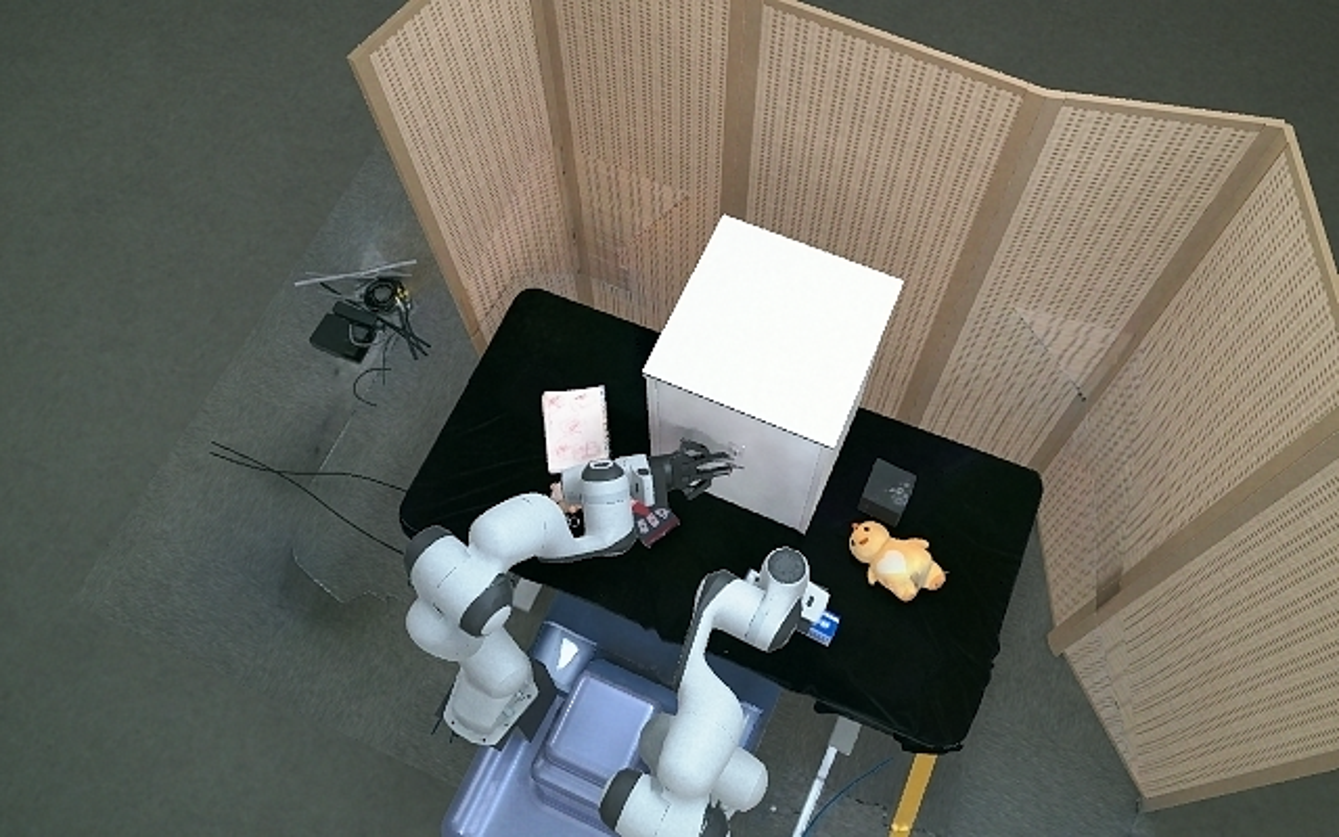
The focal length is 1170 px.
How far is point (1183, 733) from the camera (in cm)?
279.3
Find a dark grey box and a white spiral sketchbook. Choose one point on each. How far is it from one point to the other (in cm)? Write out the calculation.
Dark grey box: at (883, 503), depth: about 268.9 cm
White spiral sketchbook: at (584, 415), depth: about 287.6 cm
Offset in the image plane: about 73.0 cm
Depth offset = 287.6 - 268.9 = 18.7 cm
Total distance = sqrt(offset in the image plane^2 + depth offset^2) = sqrt(73.0^2 + 18.7^2) = 75.4 cm
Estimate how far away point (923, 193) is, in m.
2.447
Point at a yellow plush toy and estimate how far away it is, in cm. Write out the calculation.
Location: (904, 559)
Opposite edges: (849, 546), (945, 581)
Apparent size = sqrt((945 - 849)^2 + (581 - 546)^2) = 102 px
True size: about 22.8 cm
Depth = focal length * true size / apparent size = 1170 * 22.8 / 102 = 261.5 cm
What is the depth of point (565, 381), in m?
2.924
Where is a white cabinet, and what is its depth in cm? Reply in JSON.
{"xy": [752, 365], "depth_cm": 228.3}
